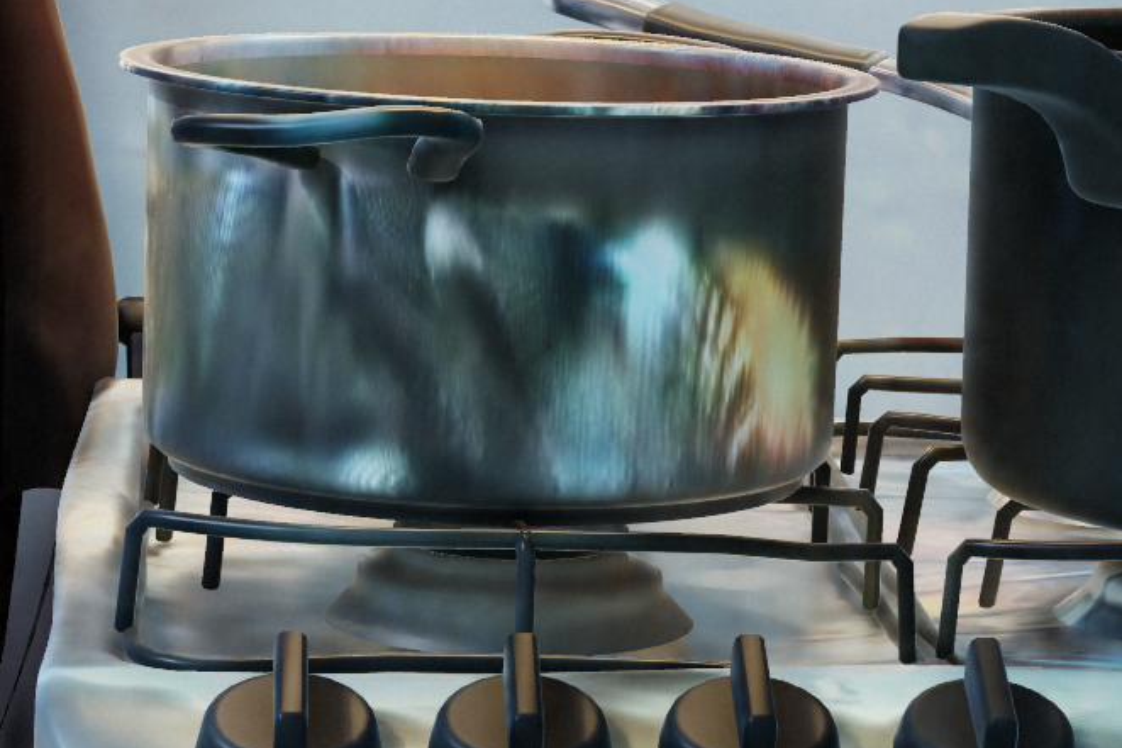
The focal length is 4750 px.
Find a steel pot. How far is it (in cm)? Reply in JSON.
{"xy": [633, 267], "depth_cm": 128.3}
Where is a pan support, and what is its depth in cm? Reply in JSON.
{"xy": [131, 584], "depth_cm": 130.0}
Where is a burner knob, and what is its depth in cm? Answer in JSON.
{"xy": [512, 716], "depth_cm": 119.9}
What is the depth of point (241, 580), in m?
1.41
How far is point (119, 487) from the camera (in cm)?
150.7
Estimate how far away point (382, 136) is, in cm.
121.2
